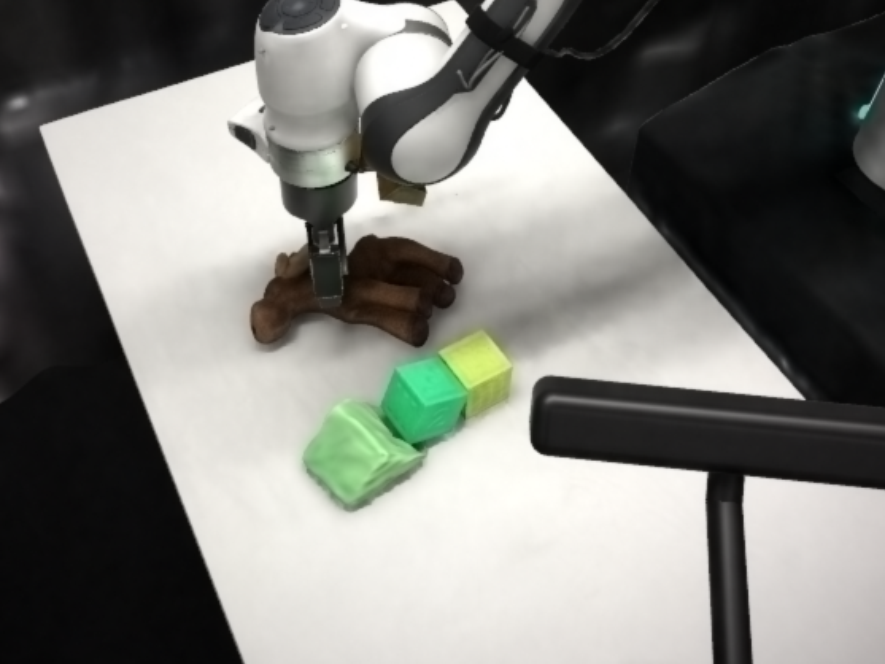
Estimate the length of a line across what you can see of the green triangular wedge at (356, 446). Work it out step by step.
True span ≈ 8.7 cm
Edge pixels: (326, 414), (390, 481)
Span in the image = √((390 - 326)² + (481 - 414)²) = 93 px
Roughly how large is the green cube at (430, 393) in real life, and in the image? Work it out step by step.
True span ≈ 7.5 cm
Edge pixels: (392, 422), (454, 376)
Span in the image = √((454 - 392)² + (422 - 376)²) = 77 px
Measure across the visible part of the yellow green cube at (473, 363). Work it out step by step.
True span ≈ 7.5 cm
Edge pixels: (461, 339), (494, 404)
Span in the image = √((494 - 461)² + (404 - 339)²) = 73 px
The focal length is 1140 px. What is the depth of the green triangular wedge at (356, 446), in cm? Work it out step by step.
Distance = focal length × true span / span in the image = 1140 × 8.7 / 93 = 106.6 cm
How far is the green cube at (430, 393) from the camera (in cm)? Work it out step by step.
Distance = focal length × true span / span in the image = 1140 × 7.5 / 77 = 111.0 cm
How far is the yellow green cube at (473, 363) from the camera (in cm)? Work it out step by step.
Distance = focal length × true span / span in the image = 1140 × 7.5 / 73 = 117.1 cm
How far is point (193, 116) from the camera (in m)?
1.465
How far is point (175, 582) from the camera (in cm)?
179.8
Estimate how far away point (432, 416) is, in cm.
109.1
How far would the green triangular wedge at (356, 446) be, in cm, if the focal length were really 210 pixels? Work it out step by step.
Distance = focal length × true span / span in the image = 210 × 8.7 / 93 = 19.6 cm
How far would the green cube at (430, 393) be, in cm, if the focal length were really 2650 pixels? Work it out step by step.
Distance = focal length × true span / span in the image = 2650 × 7.5 / 77 = 258.1 cm
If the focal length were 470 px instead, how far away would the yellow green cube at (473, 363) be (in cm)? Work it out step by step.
Distance = focal length × true span / span in the image = 470 × 7.5 / 73 = 48.3 cm
